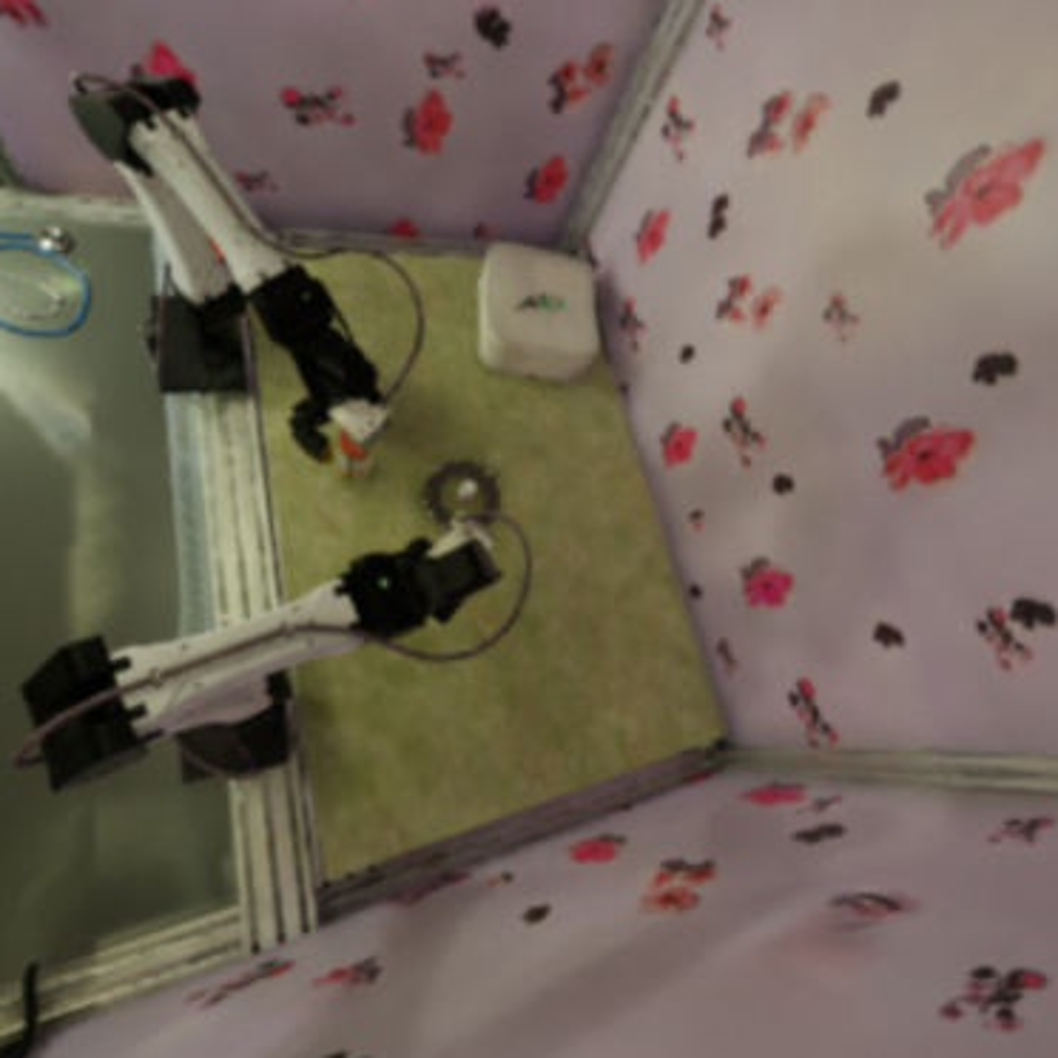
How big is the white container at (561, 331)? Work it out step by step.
Actual size ≈ 27.8 cm
Edge pixels: (538, 250), (538, 378)
Size in pixels = 378 − 250 = 128 px
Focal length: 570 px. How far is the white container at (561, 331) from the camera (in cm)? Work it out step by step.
Distance = focal length × actual size ÷ size in pixels = 570 × 27.8 ÷ 128 = 123.8 cm
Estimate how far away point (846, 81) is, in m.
0.730
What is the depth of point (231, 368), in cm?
95.9
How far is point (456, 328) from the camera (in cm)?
117.4
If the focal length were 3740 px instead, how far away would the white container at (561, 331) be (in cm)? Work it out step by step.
Distance = focal length × actual size ÷ size in pixels = 3740 × 27.8 ÷ 128 = 812.3 cm
